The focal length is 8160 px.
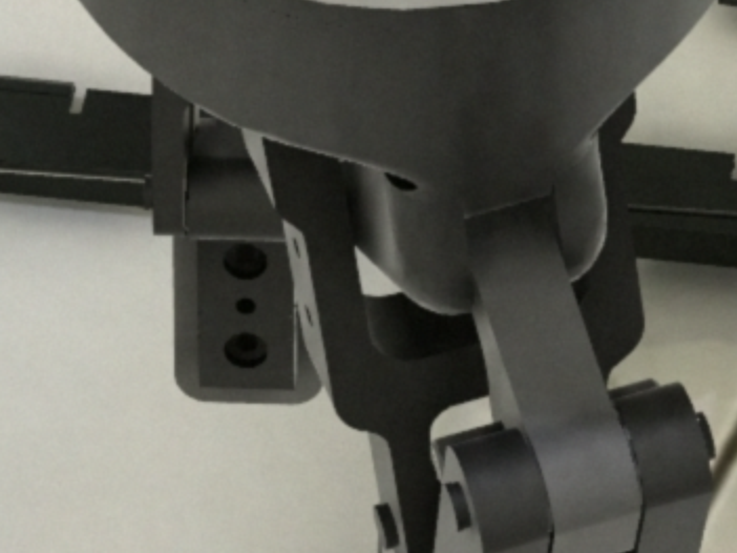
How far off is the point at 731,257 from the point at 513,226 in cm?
61.4

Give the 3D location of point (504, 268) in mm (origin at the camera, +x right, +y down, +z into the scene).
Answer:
(14, -1, 815)

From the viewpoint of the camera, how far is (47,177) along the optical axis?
1438 millimetres

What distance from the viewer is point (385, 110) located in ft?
2.59

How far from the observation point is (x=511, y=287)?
815mm

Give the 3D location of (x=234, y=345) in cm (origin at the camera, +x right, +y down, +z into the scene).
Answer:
(-2.0, 1.0, 118.9)

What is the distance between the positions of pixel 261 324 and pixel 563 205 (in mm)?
374

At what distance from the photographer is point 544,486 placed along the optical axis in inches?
31.77

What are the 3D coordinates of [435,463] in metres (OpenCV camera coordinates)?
(0.007, 0.019, 0.824)

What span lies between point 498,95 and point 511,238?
3.1 centimetres

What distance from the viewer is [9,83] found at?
1.45 m

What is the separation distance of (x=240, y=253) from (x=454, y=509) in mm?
375

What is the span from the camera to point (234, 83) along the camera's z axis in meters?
0.79

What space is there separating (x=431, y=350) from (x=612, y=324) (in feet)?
0.06

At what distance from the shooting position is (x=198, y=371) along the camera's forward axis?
119.0 cm

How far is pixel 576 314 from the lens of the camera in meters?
0.81

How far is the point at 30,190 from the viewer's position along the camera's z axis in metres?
1.44

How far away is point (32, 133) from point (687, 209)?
11.7 centimetres
